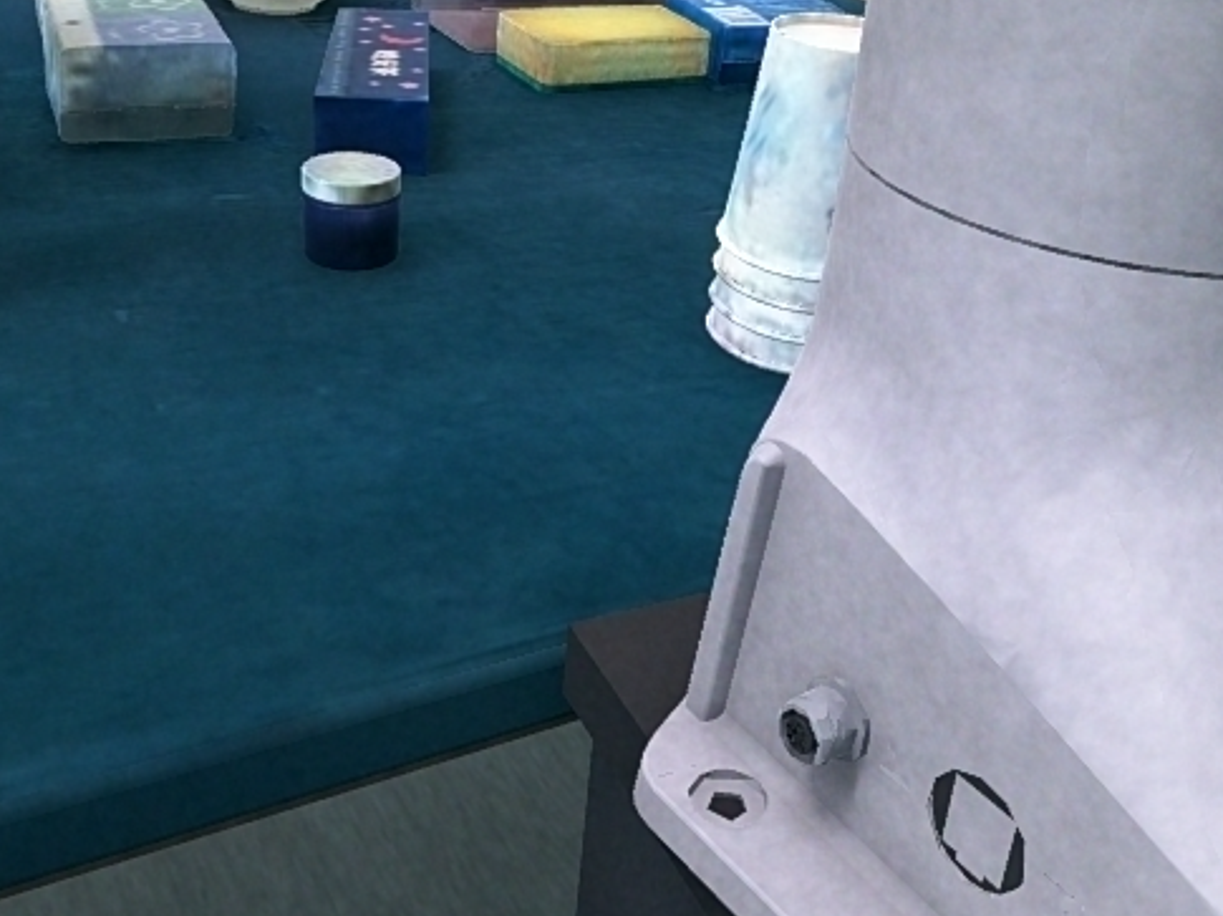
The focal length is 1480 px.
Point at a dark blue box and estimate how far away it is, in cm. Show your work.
Location: (374, 61)
Edge pixels: (315, 92), (428, 92)
Span in the image = 428 − 315 = 113 px
Real span ≈ 5.1 cm
Depth = focal length × real span / span in the image = 1480 × 5.1 / 113 = 66.8 cm
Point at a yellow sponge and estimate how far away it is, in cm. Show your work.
Location: (566, 61)
Edge pixels: (497, 52), (708, 44)
Span in the image = √((708 − 497)² + (52 − 44)²) = 211 px
Real span ≈ 12.4 cm
Depth = focal length × real span / span in the image = 1480 × 12.4 / 211 = 87.0 cm
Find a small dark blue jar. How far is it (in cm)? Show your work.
Location: (361, 235)
Edge pixels: (302, 230), (400, 230)
Span in the image = 400 − 302 = 98 px
Real span ≈ 3.8 cm
Depth = focal length × real span / span in the image = 1480 × 3.8 / 98 = 57.4 cm
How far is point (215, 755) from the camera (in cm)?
34.8
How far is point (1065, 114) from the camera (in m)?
0.245
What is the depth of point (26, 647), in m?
0.368
